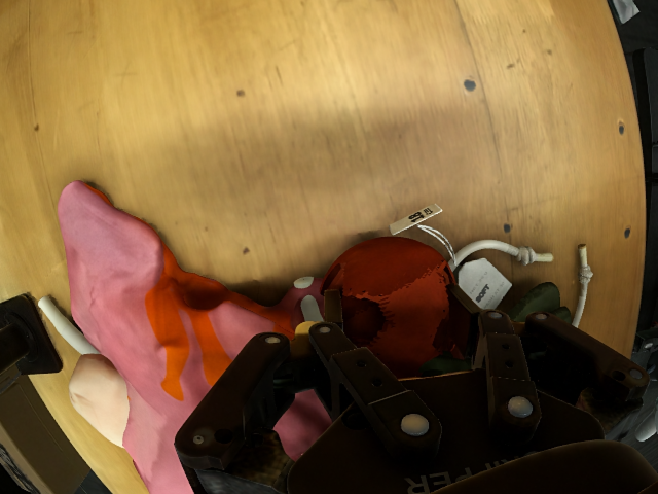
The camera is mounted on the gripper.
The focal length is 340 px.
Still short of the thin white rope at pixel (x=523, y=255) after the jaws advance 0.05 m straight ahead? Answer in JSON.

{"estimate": false}

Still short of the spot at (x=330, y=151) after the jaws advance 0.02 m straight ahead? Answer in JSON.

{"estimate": true}

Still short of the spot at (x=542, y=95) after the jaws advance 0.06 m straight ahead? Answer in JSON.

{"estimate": false}

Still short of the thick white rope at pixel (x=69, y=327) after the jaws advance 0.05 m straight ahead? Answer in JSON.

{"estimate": false}

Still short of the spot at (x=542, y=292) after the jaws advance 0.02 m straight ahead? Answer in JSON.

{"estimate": false}

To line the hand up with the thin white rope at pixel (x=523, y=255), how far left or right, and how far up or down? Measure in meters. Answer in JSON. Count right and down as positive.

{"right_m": 0.090, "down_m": -0.019}

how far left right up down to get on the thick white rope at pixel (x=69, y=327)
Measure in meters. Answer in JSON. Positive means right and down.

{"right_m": -0.232, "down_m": 0.040}

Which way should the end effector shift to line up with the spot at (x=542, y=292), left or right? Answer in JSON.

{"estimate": "right"}

